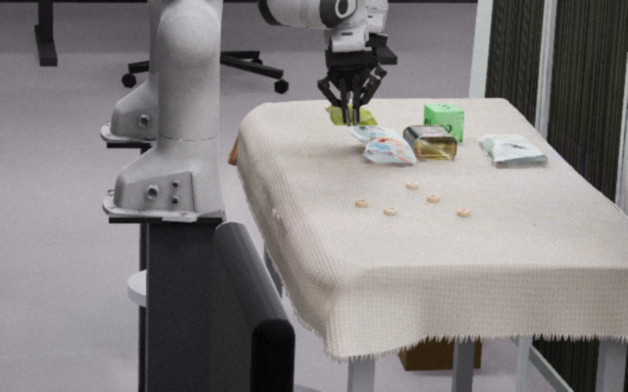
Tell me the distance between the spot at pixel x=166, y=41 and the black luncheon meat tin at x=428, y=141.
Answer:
About 0.77 meters
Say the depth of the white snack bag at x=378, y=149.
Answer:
About 3.81 meters
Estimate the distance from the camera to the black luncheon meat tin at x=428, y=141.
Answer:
About 3.86 meters
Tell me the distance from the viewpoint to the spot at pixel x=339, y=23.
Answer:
About 3.62 meters
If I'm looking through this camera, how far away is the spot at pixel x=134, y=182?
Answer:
About 3.42 meters
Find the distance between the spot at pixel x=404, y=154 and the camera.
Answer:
About 3.83 meters
